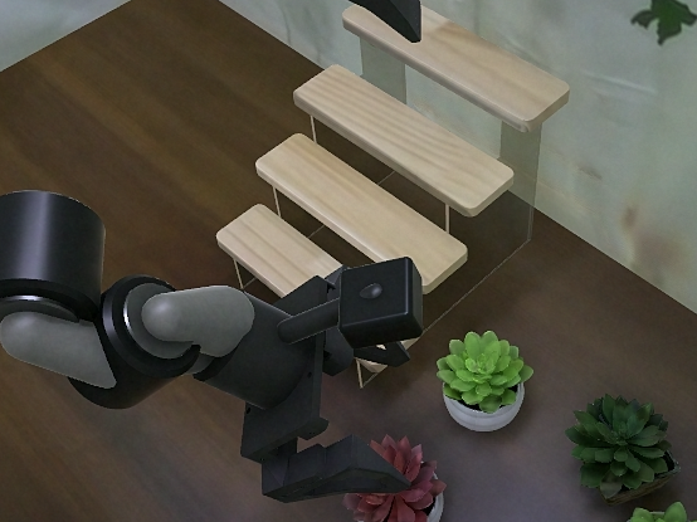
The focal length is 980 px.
The range from the camera to point (214, 9) is 1.14 metres.
Between point (146, 34) and the wooden tiered display shelf at (344, 201), the one closer to the camera is the wooden tiered display shelf at (344, 201).
The image puts the dark green succulent at (630, 434) at a depth of 0.67 metres.
The distance from the camera to point (118, 271) minus the distance to point (438, 38) comes out to 0.12 metres.
Looking at the light green succulent at (478, 400) and point (39, 145), the camera sits closer to the light green succulent at (478, 400).
Along the camera's viewing axis, point (307, 516) is 0.73 metres out.
